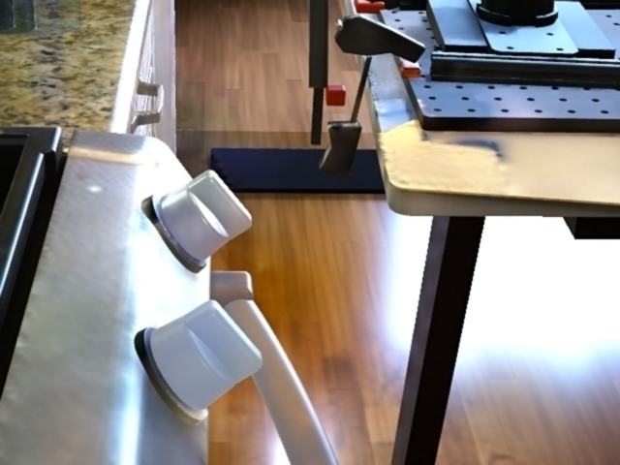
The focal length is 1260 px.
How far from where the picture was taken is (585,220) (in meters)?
0.913

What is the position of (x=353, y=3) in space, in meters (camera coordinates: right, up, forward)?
(0.042, 0.225, 1.233)

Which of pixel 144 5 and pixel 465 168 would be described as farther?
pixel 144 5

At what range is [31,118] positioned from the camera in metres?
0.837

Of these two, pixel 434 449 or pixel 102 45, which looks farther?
pixel 434 449

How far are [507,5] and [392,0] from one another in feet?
0.479

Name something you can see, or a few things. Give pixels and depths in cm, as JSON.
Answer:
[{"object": "stove knob", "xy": [225, 355], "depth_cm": 56.6}]

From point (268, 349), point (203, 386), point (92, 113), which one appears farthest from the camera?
point (92, 113)

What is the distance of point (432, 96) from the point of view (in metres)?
0.960

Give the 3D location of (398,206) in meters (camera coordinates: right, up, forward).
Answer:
(0.060, 0.017, 0.854)

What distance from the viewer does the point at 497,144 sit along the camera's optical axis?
0.909 m

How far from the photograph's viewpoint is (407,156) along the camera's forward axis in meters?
0.884

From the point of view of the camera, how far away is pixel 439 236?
1.371m

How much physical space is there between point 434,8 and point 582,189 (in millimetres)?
327

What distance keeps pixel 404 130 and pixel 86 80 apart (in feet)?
0.768

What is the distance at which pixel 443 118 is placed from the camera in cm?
92.2

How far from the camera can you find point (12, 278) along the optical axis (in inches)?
24.01

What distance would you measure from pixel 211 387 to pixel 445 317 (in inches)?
32.68
